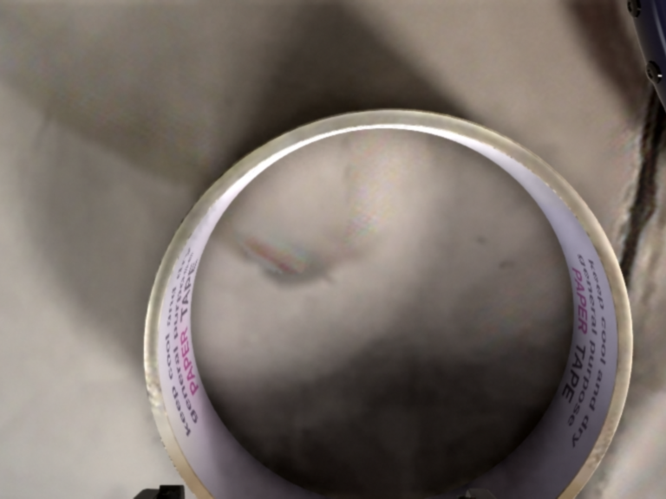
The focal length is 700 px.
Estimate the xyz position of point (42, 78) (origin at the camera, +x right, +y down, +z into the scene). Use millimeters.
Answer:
(-56, -33, 136)

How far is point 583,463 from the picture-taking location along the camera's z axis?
119 millimetres

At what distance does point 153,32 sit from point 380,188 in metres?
0.053

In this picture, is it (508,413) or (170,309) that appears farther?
(508,413)

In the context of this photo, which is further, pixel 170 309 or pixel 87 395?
pixel 87 395

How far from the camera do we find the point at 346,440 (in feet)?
0.478

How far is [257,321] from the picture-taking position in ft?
0.467

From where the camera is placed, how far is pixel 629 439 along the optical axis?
0.472 feet

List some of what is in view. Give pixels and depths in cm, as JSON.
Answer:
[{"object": "masking tape roll", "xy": [200, 433], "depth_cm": 13.2}]

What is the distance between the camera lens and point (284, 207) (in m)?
0.139

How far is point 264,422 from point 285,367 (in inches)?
0.50

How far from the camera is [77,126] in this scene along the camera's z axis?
0.137 m

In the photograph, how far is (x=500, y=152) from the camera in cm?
11.2

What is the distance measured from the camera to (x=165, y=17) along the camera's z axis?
13.4 cm

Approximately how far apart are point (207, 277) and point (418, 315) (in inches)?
1.70

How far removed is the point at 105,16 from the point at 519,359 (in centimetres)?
10.6

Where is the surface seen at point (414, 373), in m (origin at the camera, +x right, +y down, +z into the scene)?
(0.017, 0.026, 0.143)
